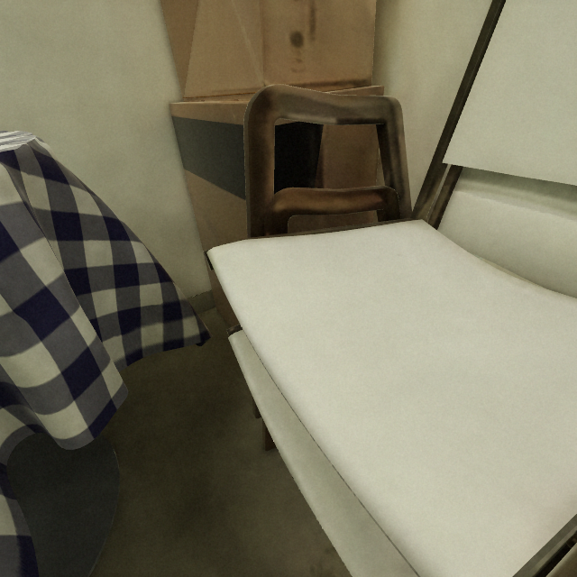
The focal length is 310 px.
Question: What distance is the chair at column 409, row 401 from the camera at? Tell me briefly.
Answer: 0.24 meters, roughly.

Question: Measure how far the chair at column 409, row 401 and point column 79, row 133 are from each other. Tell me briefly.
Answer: Roughly 1.05 meters in a straight line.

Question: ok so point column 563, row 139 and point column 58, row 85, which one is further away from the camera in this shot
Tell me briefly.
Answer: That's point column 58, row 85.

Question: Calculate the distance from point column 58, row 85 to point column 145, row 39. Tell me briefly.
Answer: It comes to 0.26 meters.

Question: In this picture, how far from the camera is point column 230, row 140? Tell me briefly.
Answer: Approximately 0.64 meters.

